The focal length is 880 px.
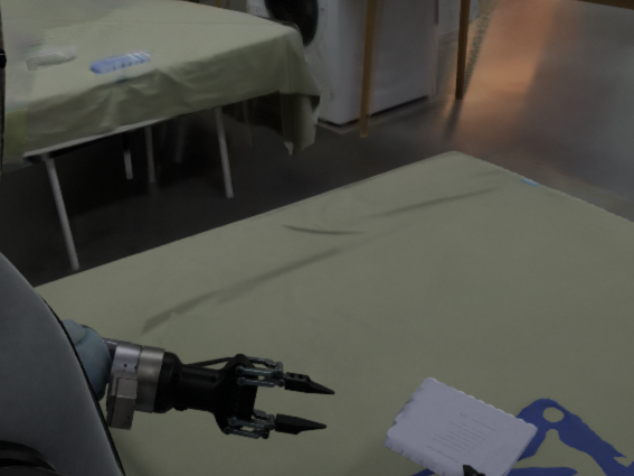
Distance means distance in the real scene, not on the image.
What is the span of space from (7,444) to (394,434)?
0.587 m

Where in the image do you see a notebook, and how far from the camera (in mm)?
[476,427], 1044 mm

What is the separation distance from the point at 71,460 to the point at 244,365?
0.484 meters

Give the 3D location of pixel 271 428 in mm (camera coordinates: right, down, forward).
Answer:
(-53, 220, 1018)

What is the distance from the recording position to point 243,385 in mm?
994

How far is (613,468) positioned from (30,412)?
0.909 m

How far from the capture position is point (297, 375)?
102.0 cm

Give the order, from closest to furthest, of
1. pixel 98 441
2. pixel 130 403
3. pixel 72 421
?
pixel 72 421 → pixel 98 441 → pixel 130 403

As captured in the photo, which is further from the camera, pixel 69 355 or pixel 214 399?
pixel 214 399

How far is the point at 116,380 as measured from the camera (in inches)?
37.19

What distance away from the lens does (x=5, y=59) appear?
0.498 m

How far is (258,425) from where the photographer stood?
1.011 m

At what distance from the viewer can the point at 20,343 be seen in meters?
0.493

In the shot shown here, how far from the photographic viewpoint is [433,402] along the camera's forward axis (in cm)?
108.3

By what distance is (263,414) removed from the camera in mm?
1036

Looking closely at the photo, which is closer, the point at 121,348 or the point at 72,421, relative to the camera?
the point at 72,421

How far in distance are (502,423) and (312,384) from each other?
243mm

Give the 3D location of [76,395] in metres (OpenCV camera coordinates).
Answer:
(-0.142, 0.093, 0.519)
